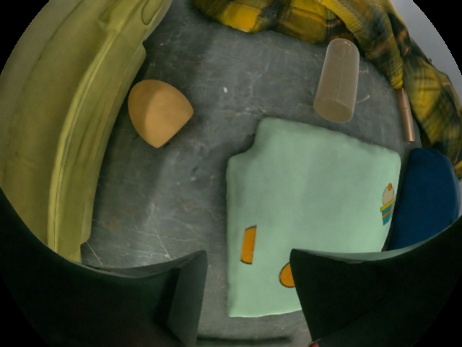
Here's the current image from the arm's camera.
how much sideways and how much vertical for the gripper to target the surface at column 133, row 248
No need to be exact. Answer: 10 centimeters left / 3 centimeters down
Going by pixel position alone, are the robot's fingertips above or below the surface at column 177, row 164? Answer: below
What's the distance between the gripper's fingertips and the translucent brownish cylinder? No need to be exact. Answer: approx. 12 centimeters
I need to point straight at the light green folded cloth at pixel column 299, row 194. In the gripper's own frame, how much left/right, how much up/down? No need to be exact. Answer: 5 centimeters right / 1 centimeter up
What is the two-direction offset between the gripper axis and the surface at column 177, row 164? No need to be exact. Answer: 5 centimeters left / 3 centimeters up
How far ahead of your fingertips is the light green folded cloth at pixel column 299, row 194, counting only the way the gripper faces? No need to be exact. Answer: approx. 4 centimeters
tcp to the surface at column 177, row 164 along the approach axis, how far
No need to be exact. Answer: approx. 5 centimeters
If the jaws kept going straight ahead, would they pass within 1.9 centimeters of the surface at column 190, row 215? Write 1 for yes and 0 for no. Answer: 0
